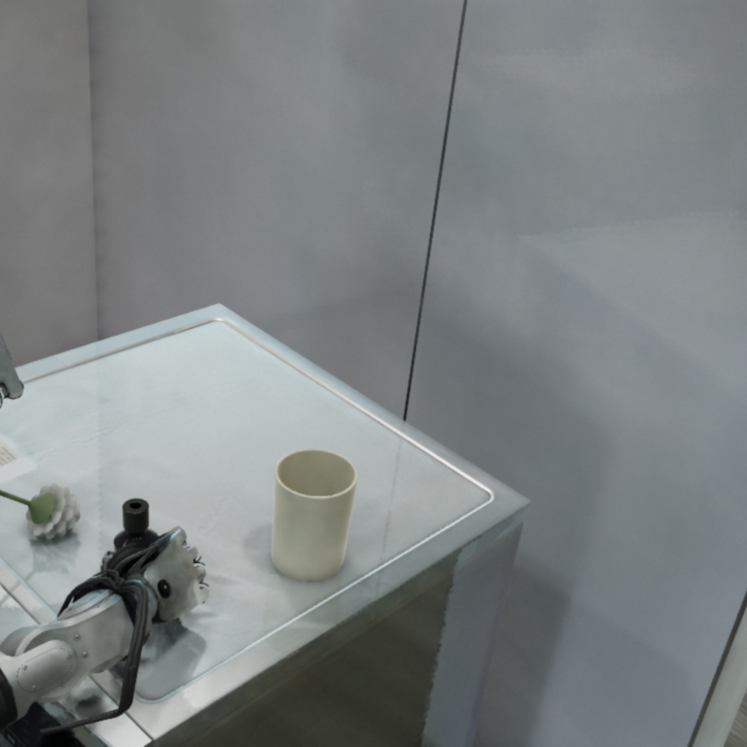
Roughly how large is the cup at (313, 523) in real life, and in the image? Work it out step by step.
Physical size ≈ 13.5 cm
Opposite edges: (310, 580), (317, 448)
Apparent size = √((317 − 310)² + (580 − 448)²) = 132 px
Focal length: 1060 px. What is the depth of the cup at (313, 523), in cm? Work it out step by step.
Distance = focal length × physical size ÷ apparent size = 1060 × 13.5 ÷ 132 = 108.4 cm
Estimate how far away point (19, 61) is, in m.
2.314
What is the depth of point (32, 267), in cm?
256.8
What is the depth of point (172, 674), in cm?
95.9
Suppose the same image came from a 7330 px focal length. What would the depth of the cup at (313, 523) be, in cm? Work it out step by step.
Distance = focal length × physical size ÷ apparent size = 7330 × 13.5 ÷ 132 = 749.7 cm
